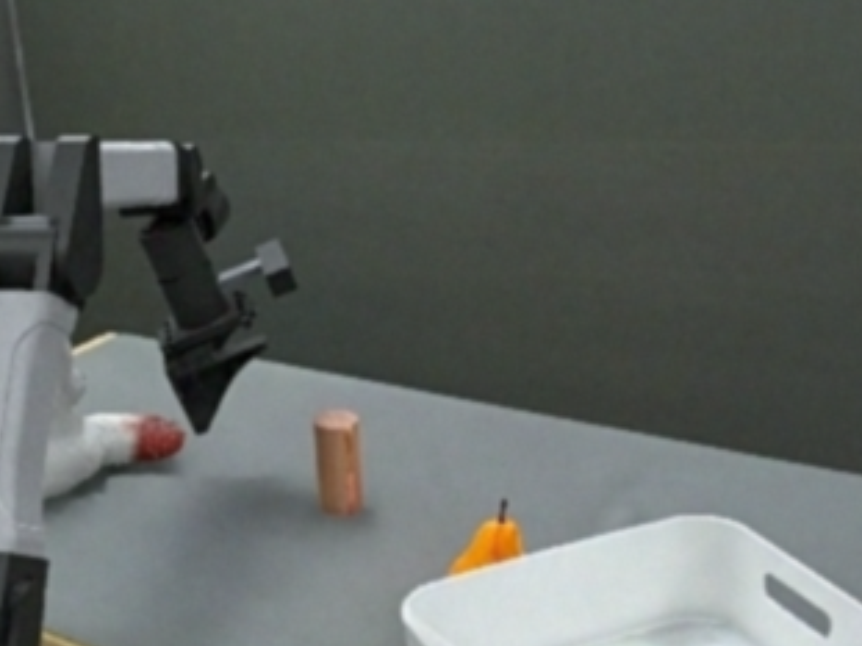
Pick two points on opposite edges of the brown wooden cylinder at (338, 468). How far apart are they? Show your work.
Real span ≈ 10.4 cm
Edges: (335, 410), (341, 515)
Span in pixels = √((341 - 335)² + (515 - 410)²) = 105 px
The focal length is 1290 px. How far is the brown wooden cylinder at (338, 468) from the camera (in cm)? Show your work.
Distance = focal length · real span / span in pixels = 1290 · 10.4 / 105 = 127.8 cm
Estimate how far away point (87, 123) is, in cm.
262.5
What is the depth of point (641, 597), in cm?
103.1
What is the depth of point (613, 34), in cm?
193.0
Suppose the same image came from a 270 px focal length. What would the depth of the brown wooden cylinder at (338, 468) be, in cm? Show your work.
Distance = focal length · real span / span in pixels = 270 · 10.4 / 105 = 26.7 cm
